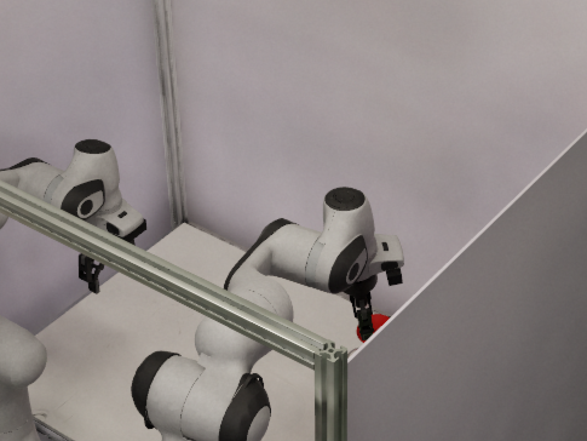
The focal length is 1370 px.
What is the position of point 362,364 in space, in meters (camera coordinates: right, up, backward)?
(0.089, -0.185, -1.766)

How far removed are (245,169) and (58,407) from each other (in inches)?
29.05

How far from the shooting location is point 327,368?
163.7 centimetres

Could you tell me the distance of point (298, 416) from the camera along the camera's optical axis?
294.1 cm

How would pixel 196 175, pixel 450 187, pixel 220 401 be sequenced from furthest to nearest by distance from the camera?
pixel 196 175 → pixel 450 187 → pixel 220 401

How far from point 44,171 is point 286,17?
0.655 meters

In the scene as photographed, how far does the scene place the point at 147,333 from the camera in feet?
10.353

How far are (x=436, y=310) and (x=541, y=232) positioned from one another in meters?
0.317

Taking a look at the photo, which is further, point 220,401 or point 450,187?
point 450,187

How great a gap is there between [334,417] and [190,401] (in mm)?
378

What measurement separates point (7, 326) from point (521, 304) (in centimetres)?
98.6

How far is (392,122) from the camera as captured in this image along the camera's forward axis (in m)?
2.921

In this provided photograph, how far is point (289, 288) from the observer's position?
327.4 cm

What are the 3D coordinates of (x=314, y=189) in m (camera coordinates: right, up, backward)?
(0.048, 0.072, -3.188)

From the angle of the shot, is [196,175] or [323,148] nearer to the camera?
[323,148]

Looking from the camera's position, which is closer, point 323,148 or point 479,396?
point 479,396

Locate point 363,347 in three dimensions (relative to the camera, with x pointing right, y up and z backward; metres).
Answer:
(0.090, -0.162, -1.751)

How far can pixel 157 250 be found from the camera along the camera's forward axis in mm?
3397

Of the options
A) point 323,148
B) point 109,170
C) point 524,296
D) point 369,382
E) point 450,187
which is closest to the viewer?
point 369,382

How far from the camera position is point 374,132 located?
9.742ft

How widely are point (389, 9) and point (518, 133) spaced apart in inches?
14.35

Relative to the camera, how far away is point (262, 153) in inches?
127.47

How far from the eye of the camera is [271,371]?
10.012ft
